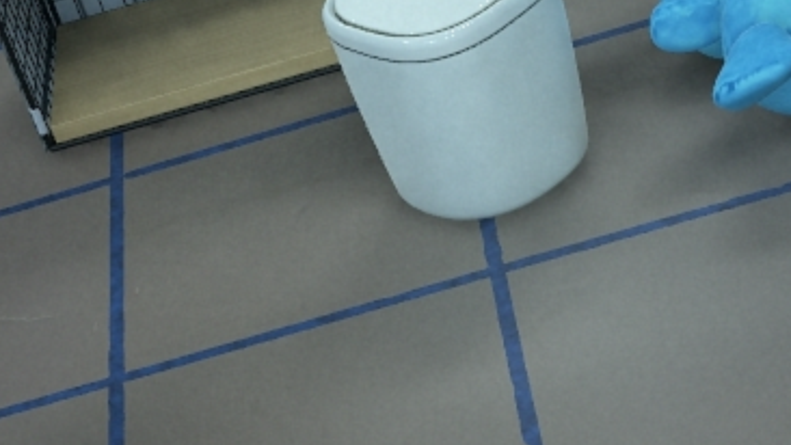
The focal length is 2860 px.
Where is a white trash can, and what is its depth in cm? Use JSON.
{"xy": [411, 50], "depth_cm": 168.4}
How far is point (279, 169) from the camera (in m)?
1.877
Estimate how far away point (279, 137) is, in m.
1.913
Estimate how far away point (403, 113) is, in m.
1.723
